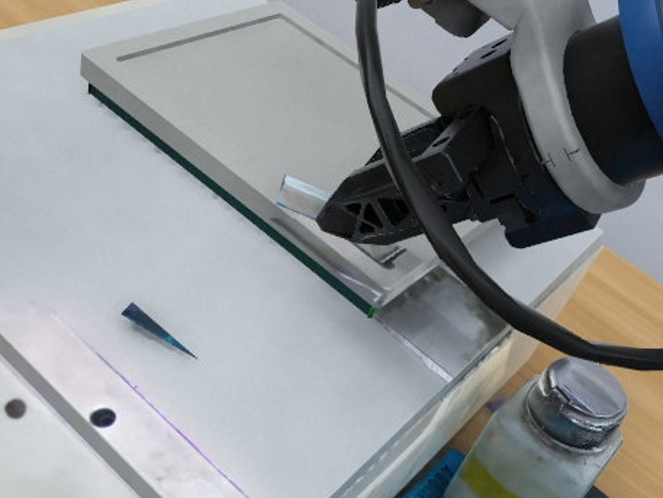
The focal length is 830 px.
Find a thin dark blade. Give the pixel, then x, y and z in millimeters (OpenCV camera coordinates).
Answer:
(135,314), at (-76, 25, 322)

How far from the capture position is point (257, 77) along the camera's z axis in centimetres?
44.6

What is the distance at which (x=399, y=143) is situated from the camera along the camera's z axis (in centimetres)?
16.8

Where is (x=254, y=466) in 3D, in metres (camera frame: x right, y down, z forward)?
(-0.027, 0.077, 0.293)

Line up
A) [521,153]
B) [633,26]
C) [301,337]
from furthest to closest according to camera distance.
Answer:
[301,337] → [521,153] → [633,26]

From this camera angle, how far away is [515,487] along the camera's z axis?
0.391 meters

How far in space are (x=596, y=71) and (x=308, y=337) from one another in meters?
0.167

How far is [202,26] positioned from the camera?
18.27 inches

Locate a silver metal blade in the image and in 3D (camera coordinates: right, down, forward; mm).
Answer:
(314, 201), at (-7, -19, 328)

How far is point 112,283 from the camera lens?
1.111ft

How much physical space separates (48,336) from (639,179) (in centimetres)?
21.5

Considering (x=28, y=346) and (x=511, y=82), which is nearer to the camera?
(x=511, y=82)

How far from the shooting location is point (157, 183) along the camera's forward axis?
39.1 centimetres

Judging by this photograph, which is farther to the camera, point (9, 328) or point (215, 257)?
point (215, 257)

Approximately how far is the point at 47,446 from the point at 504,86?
7.98 inches

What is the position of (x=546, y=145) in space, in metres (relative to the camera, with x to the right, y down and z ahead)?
(0.061, -0.029, 0.235)

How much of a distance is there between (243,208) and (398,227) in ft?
0.409

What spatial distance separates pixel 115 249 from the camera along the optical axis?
13.91 inches

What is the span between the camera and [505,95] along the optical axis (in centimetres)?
24.4
